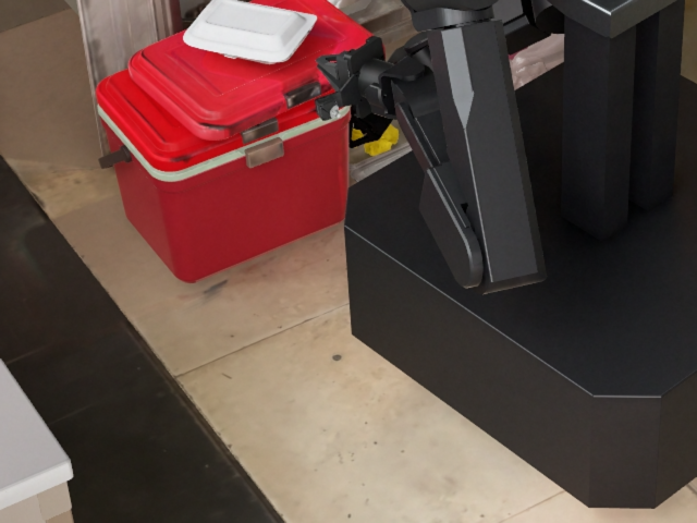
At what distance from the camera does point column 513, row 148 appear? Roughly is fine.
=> 2.6m or so.
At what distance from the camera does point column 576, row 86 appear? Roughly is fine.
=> 2.7m or so.
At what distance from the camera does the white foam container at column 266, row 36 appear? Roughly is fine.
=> 3.0m or so.
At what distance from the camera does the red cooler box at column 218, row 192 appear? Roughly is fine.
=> 3.1m or so.
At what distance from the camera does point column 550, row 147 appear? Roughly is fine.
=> 3.0m or so.
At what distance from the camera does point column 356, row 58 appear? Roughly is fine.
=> 2.8m or so.
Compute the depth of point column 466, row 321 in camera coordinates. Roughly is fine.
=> Roughly 2.8m from the viewpoint.
